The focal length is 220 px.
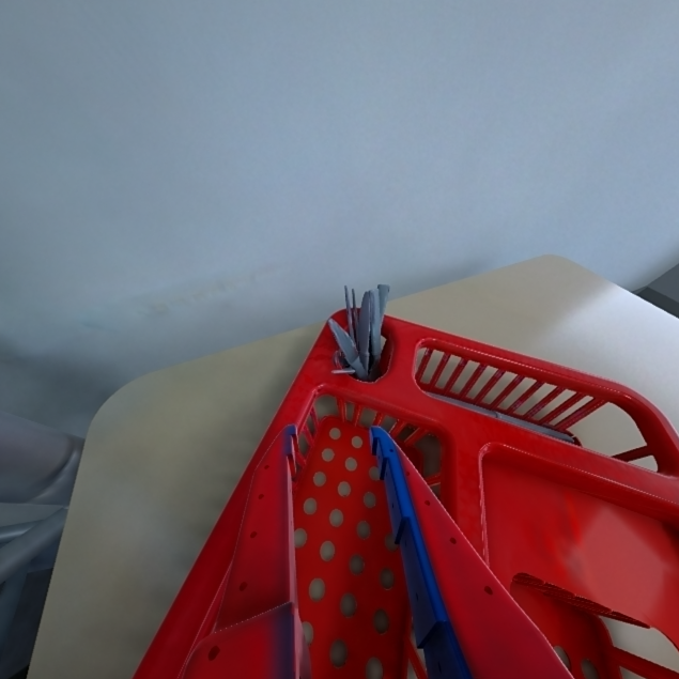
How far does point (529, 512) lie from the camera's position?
0.428 ft

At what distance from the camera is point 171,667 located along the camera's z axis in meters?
0.076

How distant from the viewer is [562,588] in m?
0.111

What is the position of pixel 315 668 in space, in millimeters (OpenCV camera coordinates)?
(-13, 182, 115)

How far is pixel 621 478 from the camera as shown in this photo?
130mm

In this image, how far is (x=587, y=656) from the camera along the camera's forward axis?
4.96 inches

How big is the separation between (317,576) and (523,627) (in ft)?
0.475

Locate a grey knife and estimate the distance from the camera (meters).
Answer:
(343, 337), 0.167 meters

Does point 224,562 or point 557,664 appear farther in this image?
point 224,562

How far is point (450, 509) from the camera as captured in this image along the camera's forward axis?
114 mm

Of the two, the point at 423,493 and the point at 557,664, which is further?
the point at 423,493

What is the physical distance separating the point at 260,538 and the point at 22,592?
1150mm

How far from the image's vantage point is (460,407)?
151mm

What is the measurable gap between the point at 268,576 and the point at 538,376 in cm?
22.8

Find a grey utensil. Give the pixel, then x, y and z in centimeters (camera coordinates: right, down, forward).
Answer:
(373, 326), at (3.0, -0.7, 18.9)

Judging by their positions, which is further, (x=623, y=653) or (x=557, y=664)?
(x=623, y=653)

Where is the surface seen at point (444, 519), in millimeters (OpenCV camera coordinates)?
(30, 53, 62)

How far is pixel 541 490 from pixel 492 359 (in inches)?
3.63

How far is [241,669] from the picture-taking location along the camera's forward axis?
34mm
